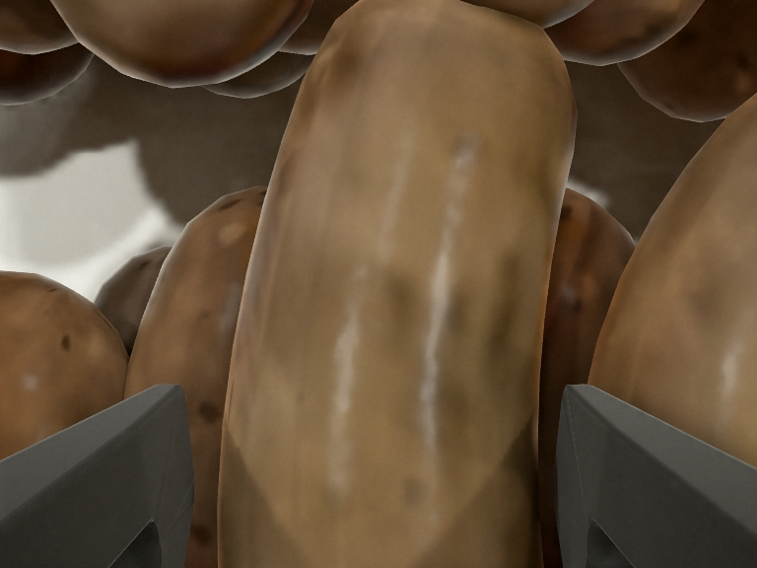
range to the spot at [169, 122] from gripper tips - 90 millimetres.
fingertips → the spot at [103, 331] - 43 millimetres.
left/right shift for the spot at [541, 385] - Right by 19 millimetres.
the spot at [541, 385] axial distance ahead of gripper - 10 millimetres.
